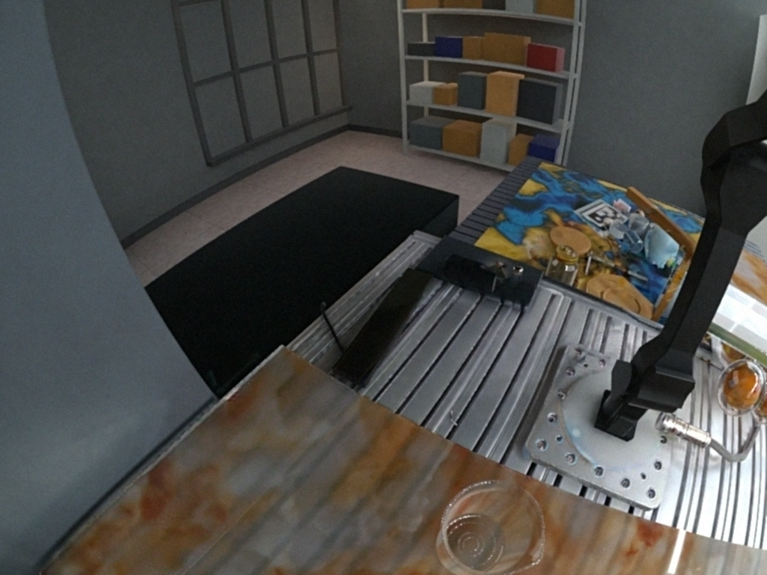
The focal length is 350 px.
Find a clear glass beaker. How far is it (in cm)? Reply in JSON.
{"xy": [500, 525], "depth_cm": 32.8}
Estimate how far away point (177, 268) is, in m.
0.860
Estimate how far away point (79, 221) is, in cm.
25.4
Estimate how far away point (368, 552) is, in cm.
32.7
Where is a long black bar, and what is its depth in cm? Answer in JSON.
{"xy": [380, 344], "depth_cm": 53.8}
